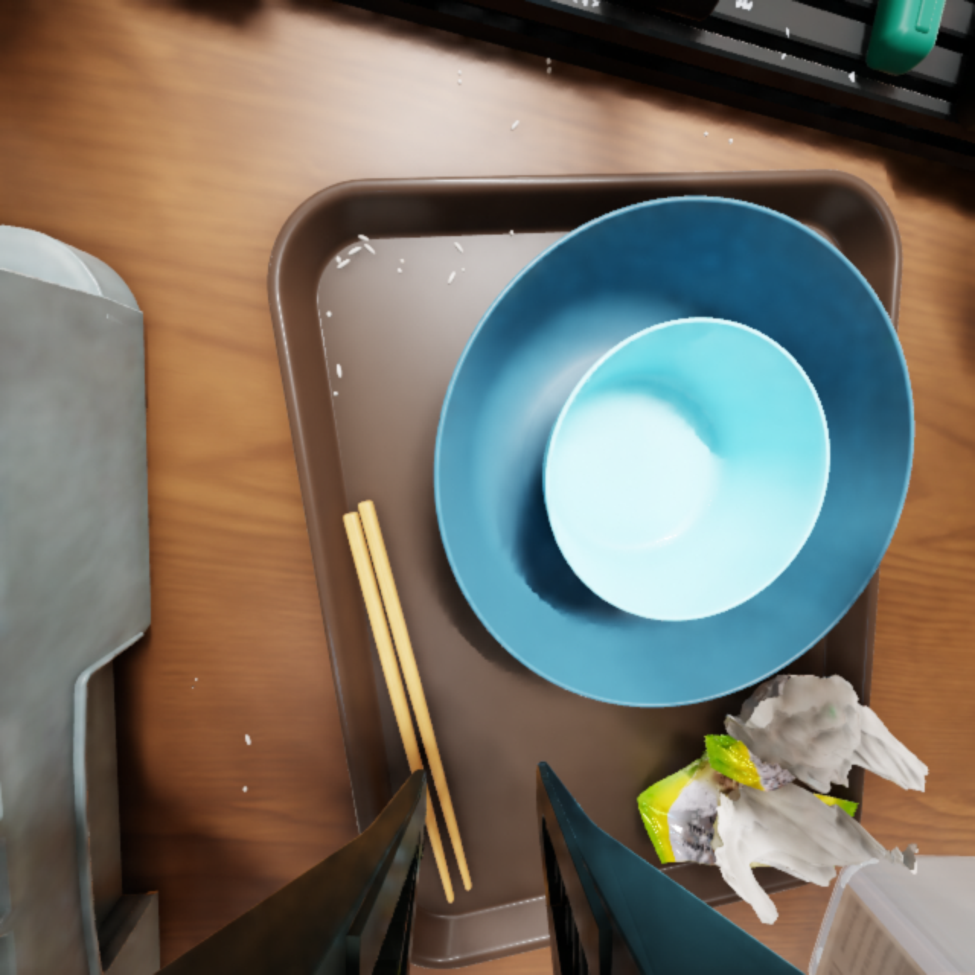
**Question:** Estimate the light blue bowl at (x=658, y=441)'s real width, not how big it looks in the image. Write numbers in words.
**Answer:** One hundred twenty millimetres.

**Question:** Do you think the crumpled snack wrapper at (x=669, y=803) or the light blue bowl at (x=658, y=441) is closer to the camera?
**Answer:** The light blue bowl.

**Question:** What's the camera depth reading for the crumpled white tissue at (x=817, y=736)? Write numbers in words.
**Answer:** Two hundred millimetres.

